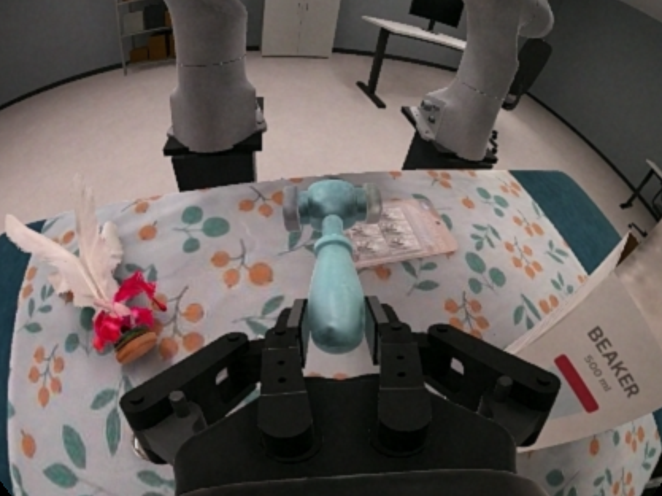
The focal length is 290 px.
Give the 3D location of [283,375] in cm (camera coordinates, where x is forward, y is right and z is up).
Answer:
(7.5, -1.3, -3.6)

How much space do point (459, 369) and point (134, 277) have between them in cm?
33.1

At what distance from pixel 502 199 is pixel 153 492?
640mm

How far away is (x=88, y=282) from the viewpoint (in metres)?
0.195

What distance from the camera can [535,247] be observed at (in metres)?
0.397

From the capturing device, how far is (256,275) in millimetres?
298

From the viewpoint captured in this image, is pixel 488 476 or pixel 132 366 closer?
pixel 488 476

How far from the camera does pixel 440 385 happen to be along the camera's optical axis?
0.099 meters

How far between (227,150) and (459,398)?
454 mm

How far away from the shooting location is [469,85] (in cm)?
42.5

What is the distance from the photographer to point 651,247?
0.228 ft

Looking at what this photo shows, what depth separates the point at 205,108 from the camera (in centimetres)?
36.1

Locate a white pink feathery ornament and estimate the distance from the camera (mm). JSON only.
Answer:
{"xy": [84, 285], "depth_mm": 190}

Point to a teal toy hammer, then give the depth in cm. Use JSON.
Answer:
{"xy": [321, 197], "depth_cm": 19.3}

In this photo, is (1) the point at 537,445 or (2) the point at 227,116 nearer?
(1) the point at 537,445

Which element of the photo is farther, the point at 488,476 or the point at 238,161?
the point at 238,161

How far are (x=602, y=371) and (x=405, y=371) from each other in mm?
152

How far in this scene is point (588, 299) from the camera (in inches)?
4.50

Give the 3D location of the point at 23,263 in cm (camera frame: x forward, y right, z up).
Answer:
(23.4, -43.4, -3.1)
